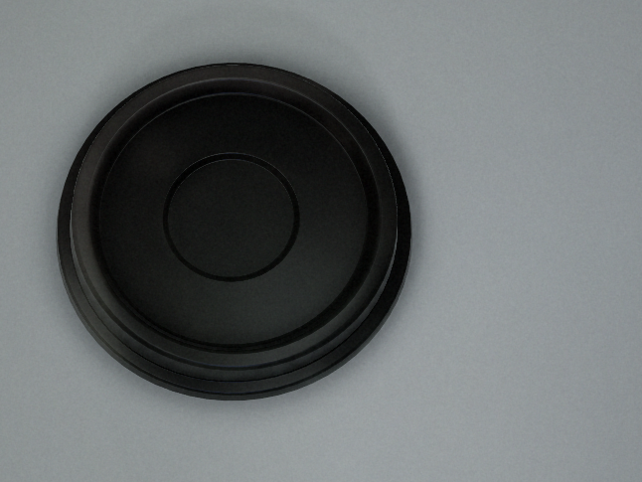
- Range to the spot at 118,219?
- about 24.7 centimetres
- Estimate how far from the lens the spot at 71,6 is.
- about 27.1 centimetres
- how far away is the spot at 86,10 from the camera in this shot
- about 27.1 centimetres
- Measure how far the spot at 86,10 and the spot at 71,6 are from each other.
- about 0.4 centimetres
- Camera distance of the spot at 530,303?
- about 26.4 centimetres
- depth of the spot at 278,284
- about 24.6 centimetres
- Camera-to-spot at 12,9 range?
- about 27.0 centimetres
